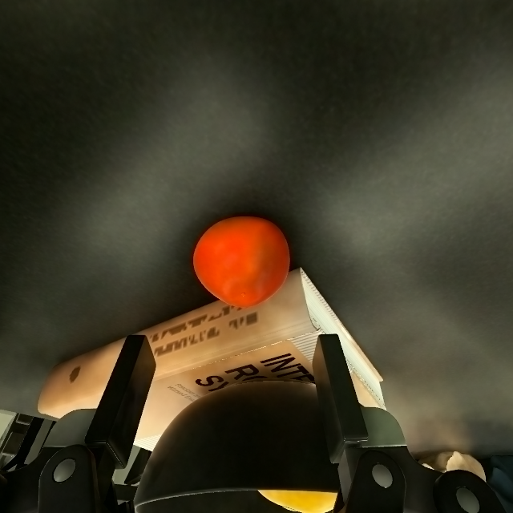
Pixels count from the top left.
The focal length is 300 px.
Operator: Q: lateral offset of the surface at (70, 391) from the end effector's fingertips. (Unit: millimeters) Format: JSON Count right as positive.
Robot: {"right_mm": -137}
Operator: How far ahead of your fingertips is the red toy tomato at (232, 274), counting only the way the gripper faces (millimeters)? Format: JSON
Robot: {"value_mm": 23}
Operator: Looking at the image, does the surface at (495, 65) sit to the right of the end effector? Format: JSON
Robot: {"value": true}
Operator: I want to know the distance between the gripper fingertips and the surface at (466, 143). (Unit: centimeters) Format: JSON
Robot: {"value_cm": 13.2}
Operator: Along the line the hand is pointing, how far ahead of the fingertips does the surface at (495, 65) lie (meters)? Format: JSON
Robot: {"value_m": 0.054}
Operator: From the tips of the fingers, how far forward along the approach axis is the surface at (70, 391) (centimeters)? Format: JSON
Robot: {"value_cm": 4.6}
